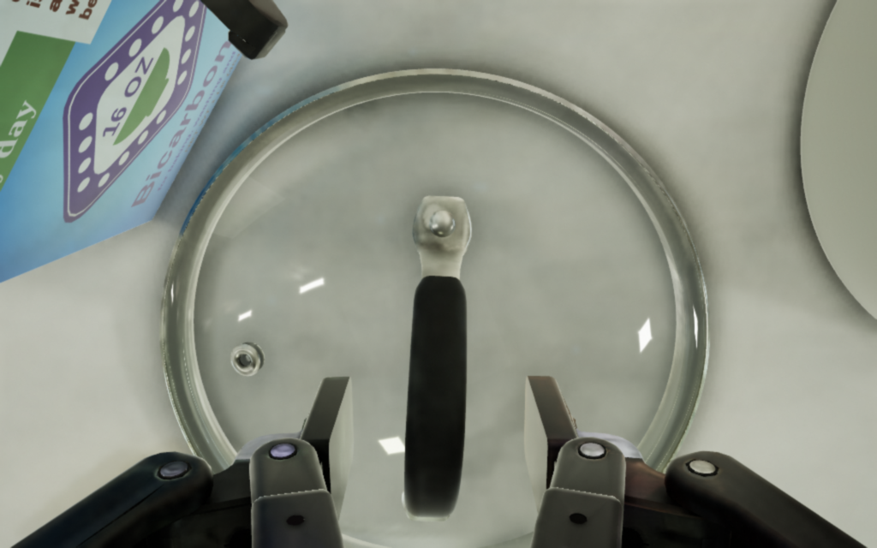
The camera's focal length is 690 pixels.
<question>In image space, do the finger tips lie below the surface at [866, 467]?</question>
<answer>no</answer>
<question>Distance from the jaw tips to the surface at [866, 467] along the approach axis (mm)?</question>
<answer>approximately 53 millimeters</answer>
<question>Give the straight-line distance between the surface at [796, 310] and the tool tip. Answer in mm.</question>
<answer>approximately 128 millimeters</answer>
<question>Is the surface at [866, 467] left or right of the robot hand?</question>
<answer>right</answer>
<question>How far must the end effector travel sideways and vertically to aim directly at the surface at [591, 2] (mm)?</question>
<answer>right 44 millimeters, then up 103 millimeters</answer>
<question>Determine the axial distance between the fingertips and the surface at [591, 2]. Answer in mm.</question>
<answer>approximately 53 millimeters</answer>
